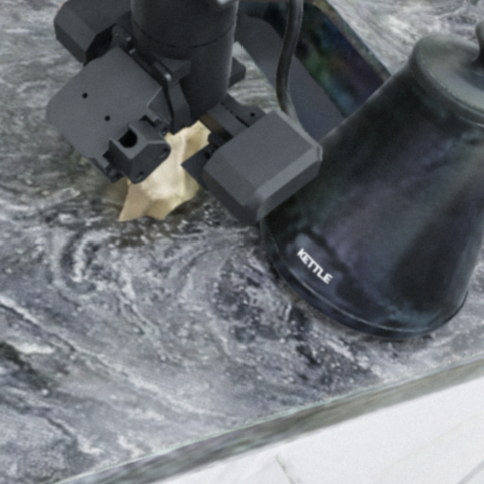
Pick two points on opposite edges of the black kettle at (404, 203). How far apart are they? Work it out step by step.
True size: about 15.1 cm
Endpoints: (322, 315), (466, 120)
Size in pixels = sqrt((466 - 322)^2 + (315 - 120)^2) = 242 px
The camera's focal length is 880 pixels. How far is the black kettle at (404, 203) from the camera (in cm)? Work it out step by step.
Distance = focal length * true size / size in pixels = 880 * 15.1 / 242 = 54.9 cm
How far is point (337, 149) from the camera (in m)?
0.55
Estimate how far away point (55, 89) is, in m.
0.64
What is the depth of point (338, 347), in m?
0.55
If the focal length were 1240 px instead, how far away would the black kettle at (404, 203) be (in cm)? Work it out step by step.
Distance = focal length * true size / size in pixels = 1240 * 15.1 / 242 = 77.4 cm
